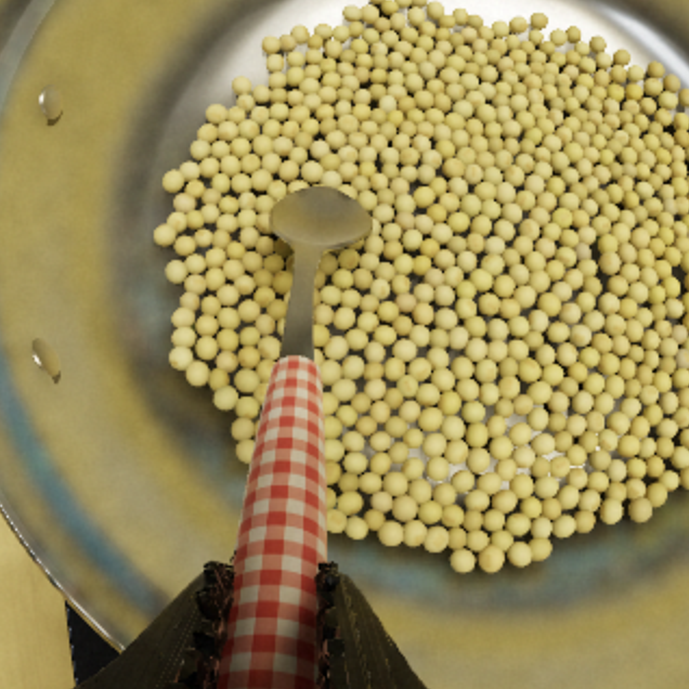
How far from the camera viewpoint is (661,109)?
22.1 centimetres

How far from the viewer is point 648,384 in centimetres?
19.6

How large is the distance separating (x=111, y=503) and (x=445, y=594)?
0.090 metres

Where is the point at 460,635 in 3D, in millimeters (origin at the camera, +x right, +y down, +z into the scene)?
(29, 72, 159)

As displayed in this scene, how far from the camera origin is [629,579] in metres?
0.171

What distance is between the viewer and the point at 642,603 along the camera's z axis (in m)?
0.162

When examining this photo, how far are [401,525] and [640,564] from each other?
0.225ft

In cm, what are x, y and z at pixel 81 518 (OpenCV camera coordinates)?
(-4.8, 3.2, 11.7)

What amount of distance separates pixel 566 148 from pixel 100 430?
16.9cm

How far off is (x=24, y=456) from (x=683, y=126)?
22.9 centimetres

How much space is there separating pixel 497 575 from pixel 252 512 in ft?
0.340

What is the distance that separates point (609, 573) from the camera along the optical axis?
0.571 feet

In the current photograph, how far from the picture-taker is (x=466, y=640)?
6.20 inches

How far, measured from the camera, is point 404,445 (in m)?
0.187

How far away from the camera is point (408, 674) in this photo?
6.2cm

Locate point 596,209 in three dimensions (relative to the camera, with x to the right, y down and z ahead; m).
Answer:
(0.082, -0.043, 0.211)

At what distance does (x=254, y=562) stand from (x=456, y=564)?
0.317 feet

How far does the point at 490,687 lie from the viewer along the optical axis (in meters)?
0.132
